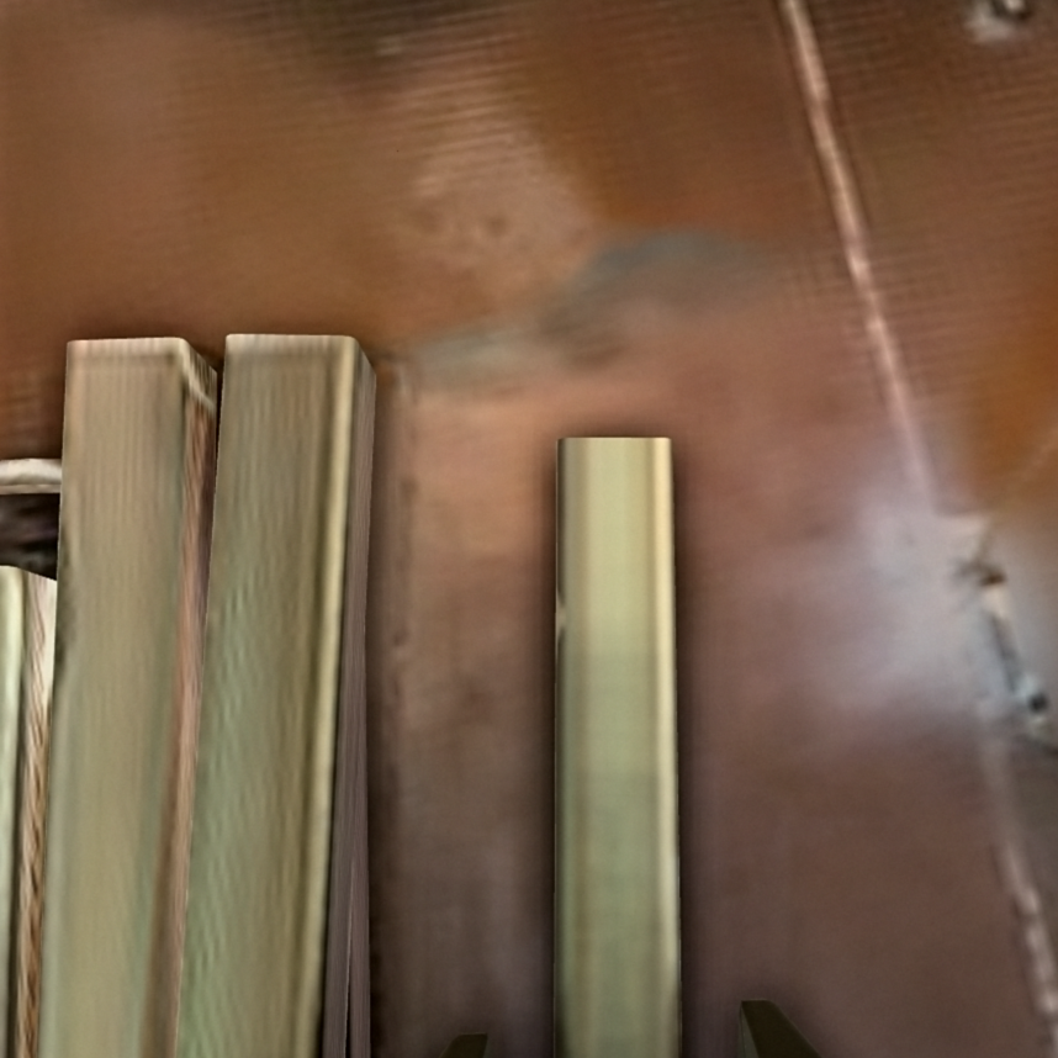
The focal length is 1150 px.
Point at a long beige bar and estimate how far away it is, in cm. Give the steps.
Pixel: (606, 902)
Edge pixels: (554, 811), (677, 811)
Span in the image = 677 - 554 = 123 px
True span ≈ 1.2 cm
Distance = focal length * true span / span in the image = 1150 * 1.2 / 123 = 11.2 cm
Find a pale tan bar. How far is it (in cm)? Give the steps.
Pixel: (289, 799)
Edge pixels: (196, 758), (358, 765)
Span in the image = sqrt((358 - 196)^2 + (765 - 758)^2) = 162 px
True span ≈ 1.5 cm
Distance = focal length * true span / span in the image = 1150 * 1.5 / 162 = 10.6 cm
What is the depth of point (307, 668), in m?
0.10
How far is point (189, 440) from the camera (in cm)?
11.9
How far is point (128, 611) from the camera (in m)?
0.11
